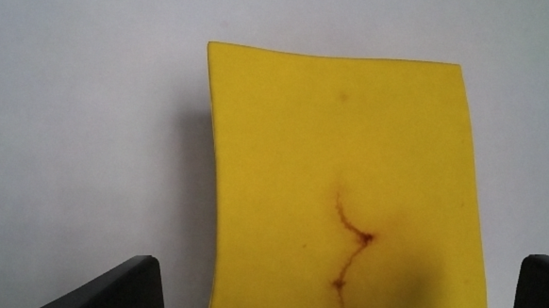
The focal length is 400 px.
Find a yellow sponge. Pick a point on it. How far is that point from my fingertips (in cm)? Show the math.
Where the fingertips would meet: pixel (339, 286), depth ≈ 11.2 cm
Yellow sponge: pixel (325, 276), depth ≈ 13.7 cm
Forward = object depth - fingertip depth = 13.7 - 11.2 = 2.5 cm
Right of the fingertips ≈ -0.2 cm
Down from the fingertips ≈ 0.3 cm
Distance = sqrt(forward^2 + right^2 + down^2) = sqrt(2.5^2 + (-0.2)^2 + 0.3^2) = 2.5 cm
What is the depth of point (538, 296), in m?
0.103
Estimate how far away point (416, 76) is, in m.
0.160
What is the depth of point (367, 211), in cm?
14.4
